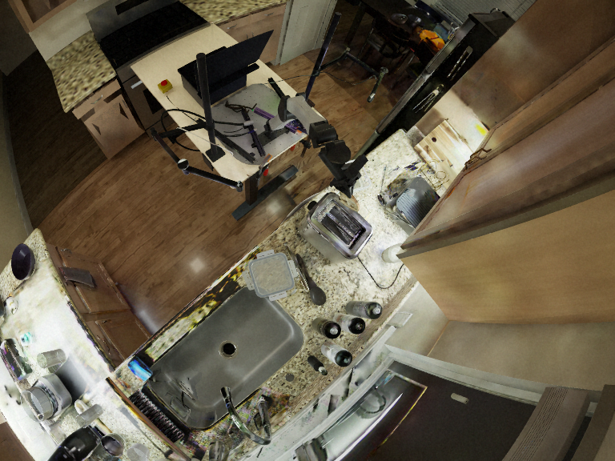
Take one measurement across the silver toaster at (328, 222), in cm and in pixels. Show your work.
Real size ~ 28.9 cm
Endpoints: (308, 205), (361, 251)
Apparent size = sqrt((361 - 308)**2 + (251 - 205)**2) = 70 px
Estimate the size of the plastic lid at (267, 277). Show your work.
Real size ~ 21.3 cm
Endpoints: (256, 294), (285, 255)
Apparent size = sqrt((285 - 256)**2 + (294 - 255)**2) = 49 px
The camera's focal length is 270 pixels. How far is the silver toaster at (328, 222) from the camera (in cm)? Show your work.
Distance = focal length * real size / apparent size = 270 * 28.9 / 70 = 111.5 cm
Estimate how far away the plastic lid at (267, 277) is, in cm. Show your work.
Distance = focal length * real size / apparent size = 270 * 21.3 / 49 = 117.4 cm
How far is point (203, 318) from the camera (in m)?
1.039
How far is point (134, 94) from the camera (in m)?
1.473
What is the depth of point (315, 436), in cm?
80.2
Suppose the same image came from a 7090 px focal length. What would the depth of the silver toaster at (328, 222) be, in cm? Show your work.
Distance = focal length * real size / apparent size = 7090 * 28.9 / 70 = 2927.2 cm
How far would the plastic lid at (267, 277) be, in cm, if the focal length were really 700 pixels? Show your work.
Distance = focal length * real size / apparent size = 700 * 21.3 / 49 = 304.3 cm
